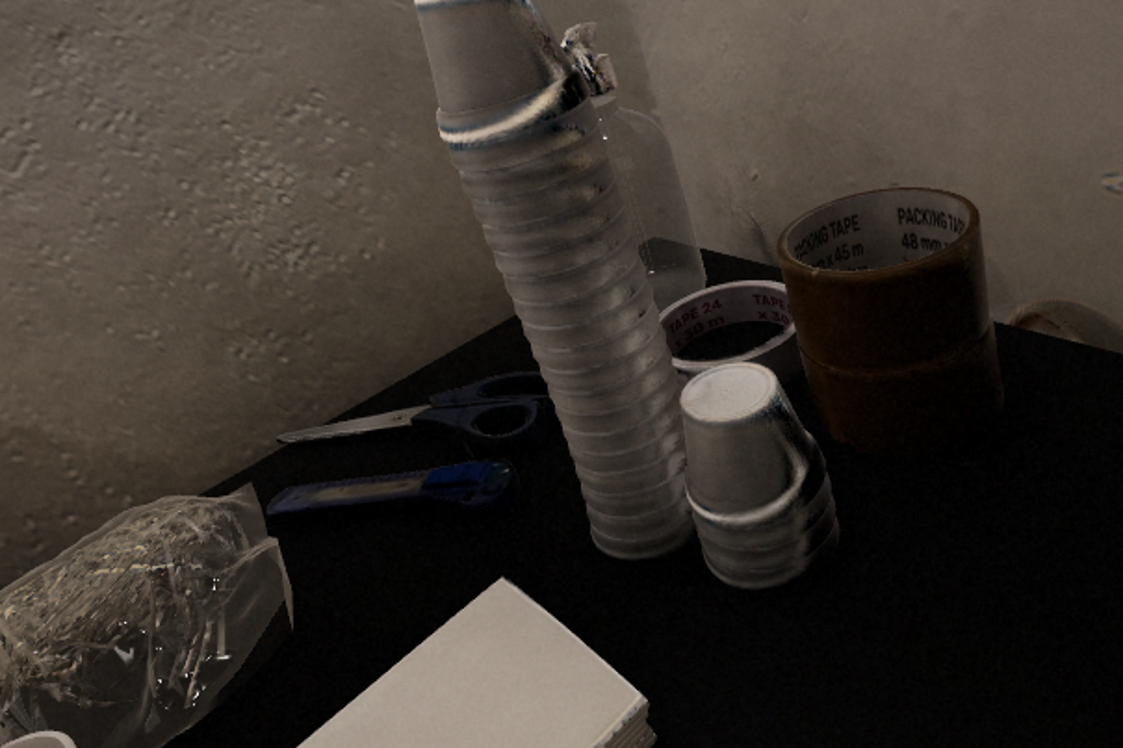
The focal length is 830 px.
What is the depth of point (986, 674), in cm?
26.5
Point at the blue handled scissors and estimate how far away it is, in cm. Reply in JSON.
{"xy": [528, 403], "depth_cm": 45.7}
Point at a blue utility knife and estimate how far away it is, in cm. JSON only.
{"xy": [429, 490], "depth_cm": 41.5}
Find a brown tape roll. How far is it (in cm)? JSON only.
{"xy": [910, 245], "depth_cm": 39.2}
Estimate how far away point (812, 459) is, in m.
0.313
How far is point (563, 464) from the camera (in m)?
0.424
